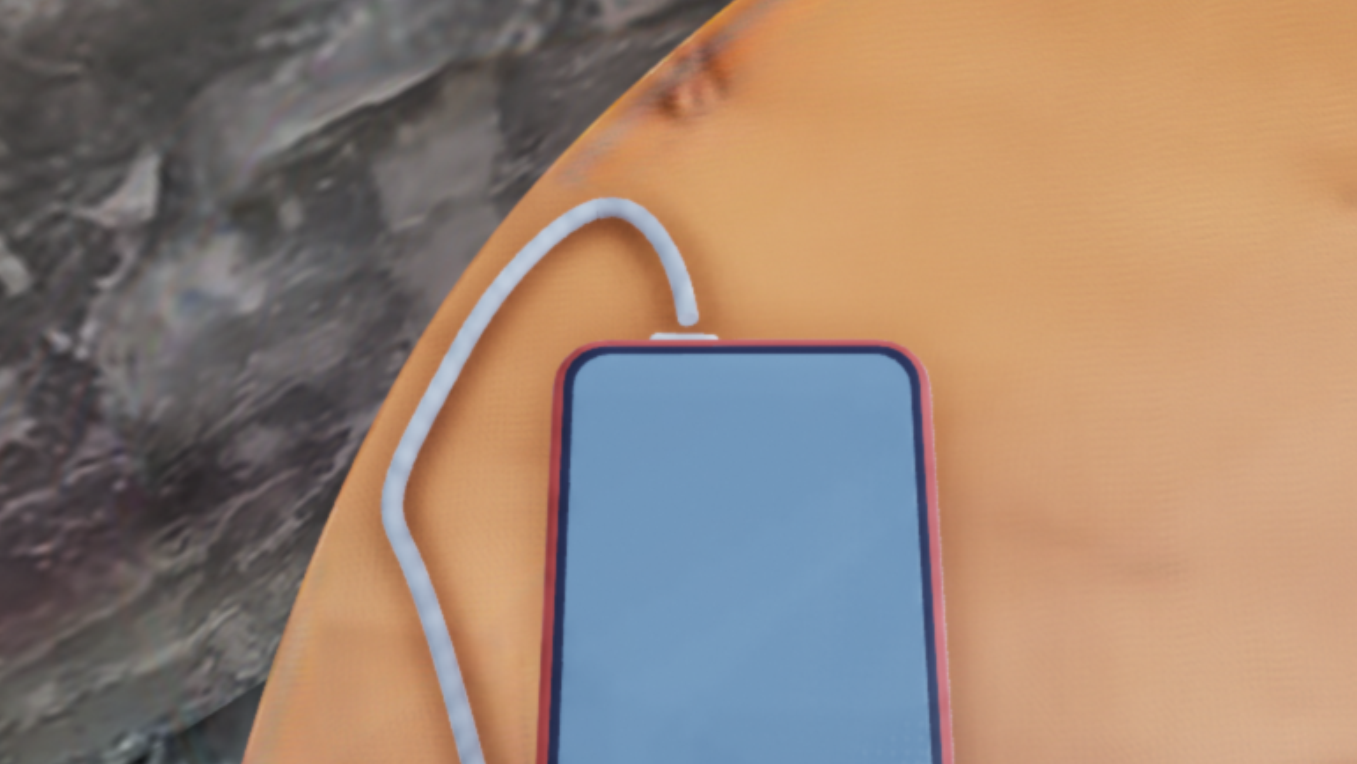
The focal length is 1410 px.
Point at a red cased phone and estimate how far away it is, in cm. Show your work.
Location: (787, 513)
Edge pixels: (538, 715), (949, 715)
Size in the image = 949 - 538 = 411 px
True size ≈ 7.7 cm
Depth = focal length · true size / size in the image = 1410 · 7.7 / 411 = 26.4 cm
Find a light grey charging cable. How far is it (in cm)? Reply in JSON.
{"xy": [393, 497], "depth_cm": 31.7}
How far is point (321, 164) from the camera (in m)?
0.578
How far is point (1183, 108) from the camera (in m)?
0.362
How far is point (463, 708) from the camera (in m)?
0.300
